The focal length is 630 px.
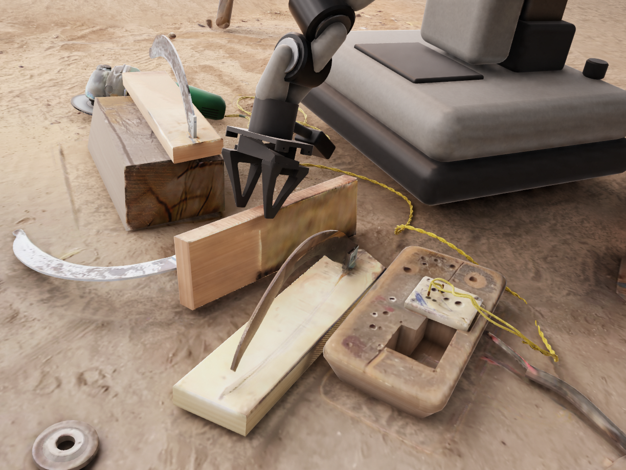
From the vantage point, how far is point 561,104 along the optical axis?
1042 millimetres

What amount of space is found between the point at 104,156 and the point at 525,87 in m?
0.711

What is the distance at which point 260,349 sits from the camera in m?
0.698

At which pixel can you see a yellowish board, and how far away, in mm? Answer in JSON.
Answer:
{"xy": [267, 352], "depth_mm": 696}

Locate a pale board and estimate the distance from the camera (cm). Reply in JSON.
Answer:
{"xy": [175, 112], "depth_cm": 99.7}

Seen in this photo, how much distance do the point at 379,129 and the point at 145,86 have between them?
410 mm

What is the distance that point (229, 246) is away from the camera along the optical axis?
791mm

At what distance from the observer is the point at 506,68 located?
1.167 metres

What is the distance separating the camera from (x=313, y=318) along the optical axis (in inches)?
29.69

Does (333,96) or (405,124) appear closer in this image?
(405,124)

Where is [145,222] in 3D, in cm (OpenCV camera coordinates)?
(-24.7, -1.9, 93.2)

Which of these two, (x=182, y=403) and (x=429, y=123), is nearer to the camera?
(x=182, y=403)

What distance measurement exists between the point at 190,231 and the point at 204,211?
0.703 ft

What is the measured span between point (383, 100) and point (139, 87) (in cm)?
41.8

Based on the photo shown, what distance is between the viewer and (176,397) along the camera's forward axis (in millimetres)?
646

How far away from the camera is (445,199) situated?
0.993 metres

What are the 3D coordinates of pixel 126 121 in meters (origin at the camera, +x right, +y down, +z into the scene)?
(-0.301, -0.183, 1.016)

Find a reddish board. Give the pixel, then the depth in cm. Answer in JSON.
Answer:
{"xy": [223, 261], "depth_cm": 79.2}

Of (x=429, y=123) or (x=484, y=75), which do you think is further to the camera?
(x=484, y=75)

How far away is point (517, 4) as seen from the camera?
1.060 m
